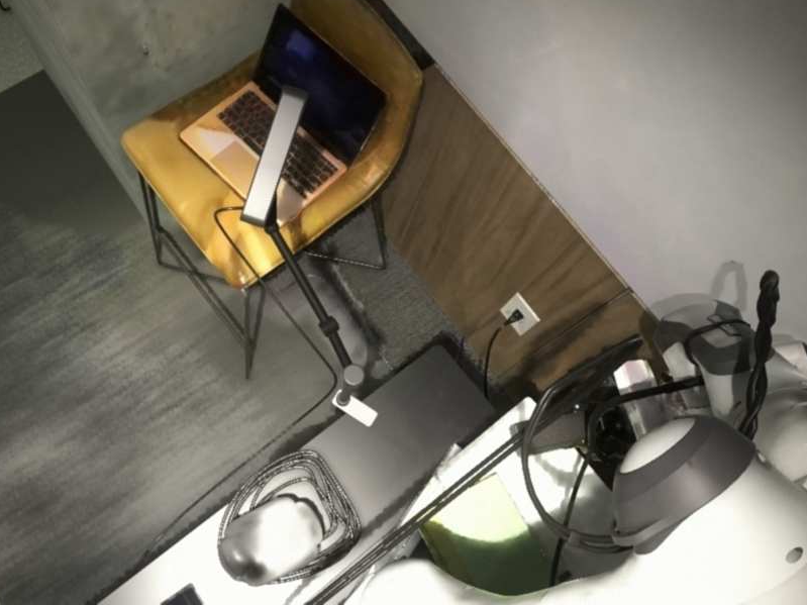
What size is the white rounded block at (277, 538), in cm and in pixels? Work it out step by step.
True size ~ 15.3 cm
Endpoints: (223, 566), (318, 518)
Size in the image = sqrt((318 - 223)**2 + (566 - 518)**2) = 106 px
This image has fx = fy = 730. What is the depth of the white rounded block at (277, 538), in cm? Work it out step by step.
Depth = focal length * true size / size in the image = 730 * 15.3 / 106 = 105.4 cm
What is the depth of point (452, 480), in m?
1.119
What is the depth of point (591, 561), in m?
1.086
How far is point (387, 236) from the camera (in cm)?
230.0
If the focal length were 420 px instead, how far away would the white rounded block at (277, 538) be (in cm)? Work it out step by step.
Depth = focal length * true size / size in the image = 420 * 15.3 / 106 = 60.6 cm
